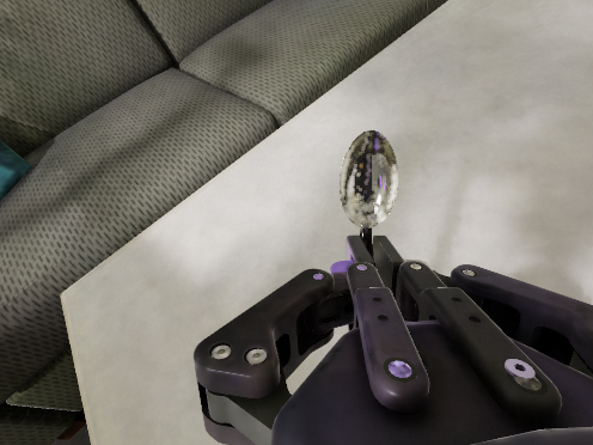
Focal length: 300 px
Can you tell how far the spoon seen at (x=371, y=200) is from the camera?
16.4 centimetres.
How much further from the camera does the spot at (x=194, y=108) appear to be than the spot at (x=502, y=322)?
59.1 centimetres.
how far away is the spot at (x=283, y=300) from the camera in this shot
10.3 centimetres.
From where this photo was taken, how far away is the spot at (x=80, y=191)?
61.4 centimetres.
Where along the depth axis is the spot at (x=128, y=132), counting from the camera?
71.2 centimetres.
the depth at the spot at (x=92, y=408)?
35.6 centimetres.
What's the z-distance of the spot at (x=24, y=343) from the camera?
54.8 centimetres.
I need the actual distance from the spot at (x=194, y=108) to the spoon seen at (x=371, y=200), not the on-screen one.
66.2 centimetres.
